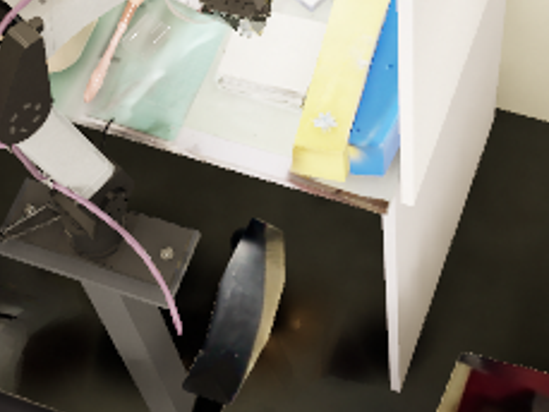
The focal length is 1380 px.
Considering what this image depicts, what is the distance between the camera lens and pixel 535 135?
8.052ft

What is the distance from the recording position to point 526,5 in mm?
2175

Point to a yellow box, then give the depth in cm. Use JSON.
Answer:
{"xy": [351, 70], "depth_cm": 159.8}

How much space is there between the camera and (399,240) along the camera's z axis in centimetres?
176.7

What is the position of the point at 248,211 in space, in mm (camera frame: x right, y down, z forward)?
(-47, 10, 2438)

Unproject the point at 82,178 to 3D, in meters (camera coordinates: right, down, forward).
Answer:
(-0.199, -0.029, 1.425)

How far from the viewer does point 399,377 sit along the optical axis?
2207 mm

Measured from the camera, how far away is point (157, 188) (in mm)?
2475

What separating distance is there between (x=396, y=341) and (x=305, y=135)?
1.924 ft

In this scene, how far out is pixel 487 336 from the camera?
7.548 ft

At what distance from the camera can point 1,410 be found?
5.971 feet

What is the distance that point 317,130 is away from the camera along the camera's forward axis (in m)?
1.568
